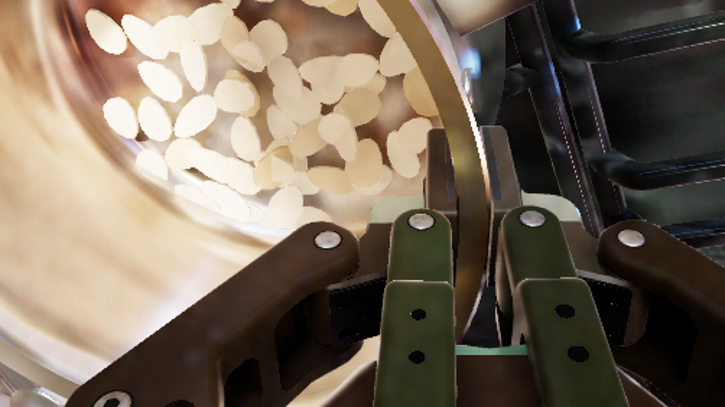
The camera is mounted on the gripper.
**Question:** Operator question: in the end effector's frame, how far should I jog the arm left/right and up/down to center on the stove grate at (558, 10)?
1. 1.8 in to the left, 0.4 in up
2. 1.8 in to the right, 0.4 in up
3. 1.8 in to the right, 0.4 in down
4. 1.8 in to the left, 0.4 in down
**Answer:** 3. 1.8 in to the right, 0.4 in down

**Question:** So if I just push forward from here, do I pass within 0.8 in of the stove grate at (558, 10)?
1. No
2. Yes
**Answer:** 1. No

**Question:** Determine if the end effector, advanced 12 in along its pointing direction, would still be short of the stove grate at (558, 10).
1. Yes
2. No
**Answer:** 2. No

